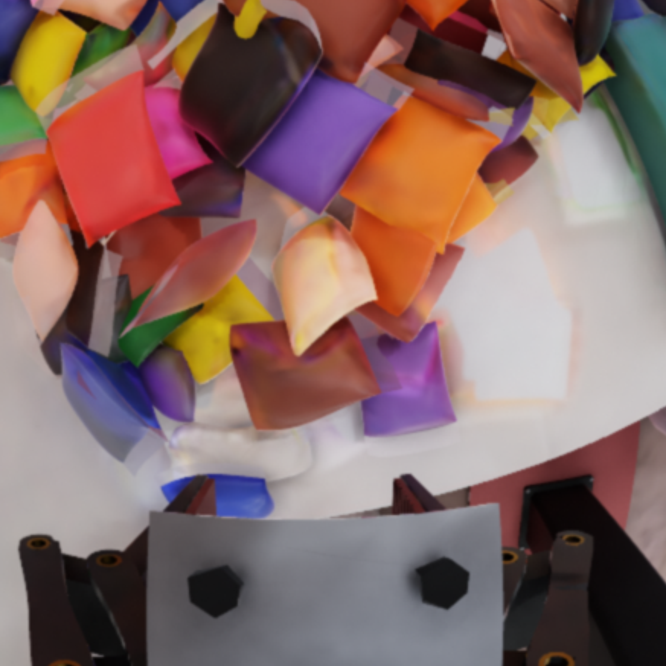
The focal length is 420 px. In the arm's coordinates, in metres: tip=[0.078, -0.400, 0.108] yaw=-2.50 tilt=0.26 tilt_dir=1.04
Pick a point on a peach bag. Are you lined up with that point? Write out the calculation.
Peach bag: pixel (313, 276)
Spot straight below the gripper: (331, 443)
Error right in the picture ≈ -0.003 m
Error up in the picture ≈ 0.092 m
Picture right, in the arm's axes = (cos(yaw), sin(yaw)) = (cos(-2.50), sin(-2.50)) = (-0.801, -0.598)
Picture up, in the arm's axes = (-sin(yaw), cos(yaw)) = (0.598, -0.801)
Move = error right × picture right + error up × picture up = -0.003 × (-0.801, -0.598) + 0.092 × (0.598, -0.801) = (0.057, -0.072) m
Goal = tip + move = (0.078, -0.400) + (0.057, -0.072) = (0.135, -0.472) m
Distance to move = √(0.057² + (-0.072)²) = 0.092 m
Lined up (within 0.02 m)? 0.092 ≥ 0.02, so no
